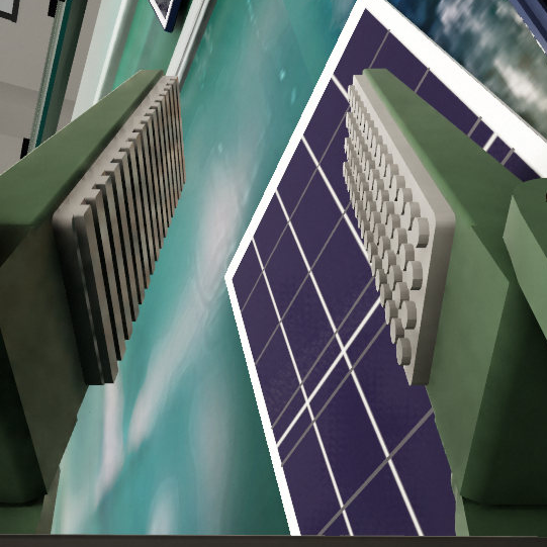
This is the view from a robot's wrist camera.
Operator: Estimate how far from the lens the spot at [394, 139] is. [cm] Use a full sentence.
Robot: From where the picture was taken, the spot at [394, 139] is about 7.8cm away.
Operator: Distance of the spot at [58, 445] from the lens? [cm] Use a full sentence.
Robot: From where the picture was taken, the spot at [58, 445] is about 5.8cm away.
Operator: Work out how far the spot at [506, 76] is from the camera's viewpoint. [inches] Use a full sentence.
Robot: From the lens, the spot at [506, 76] is about 5.9in away.
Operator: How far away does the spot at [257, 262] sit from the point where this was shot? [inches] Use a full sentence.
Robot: Looking through the camera, the spot at [257, 262] is about 10.4in away.
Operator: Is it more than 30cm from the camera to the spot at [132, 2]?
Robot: yes
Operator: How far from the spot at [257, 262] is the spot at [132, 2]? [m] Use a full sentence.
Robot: Measured point to point, the spot at [132, 2] and the spot at [257, 262] are 0.653m apart.
